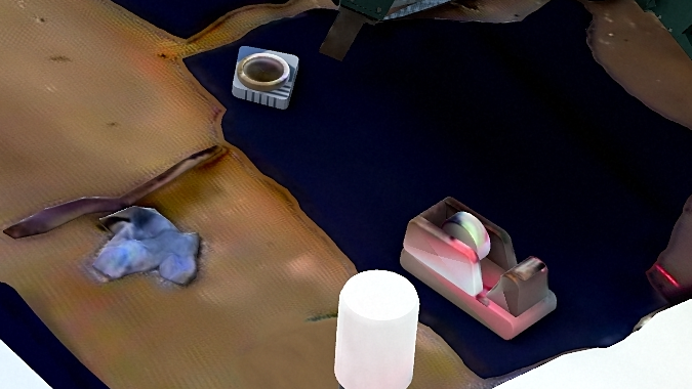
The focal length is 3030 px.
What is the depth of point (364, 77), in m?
3.066
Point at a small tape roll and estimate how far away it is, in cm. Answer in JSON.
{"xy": [259, 78], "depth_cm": 303.2}
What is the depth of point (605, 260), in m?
2.869
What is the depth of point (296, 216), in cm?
291.2
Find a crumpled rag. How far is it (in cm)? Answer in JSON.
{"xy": [170, 250], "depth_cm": 285.9}
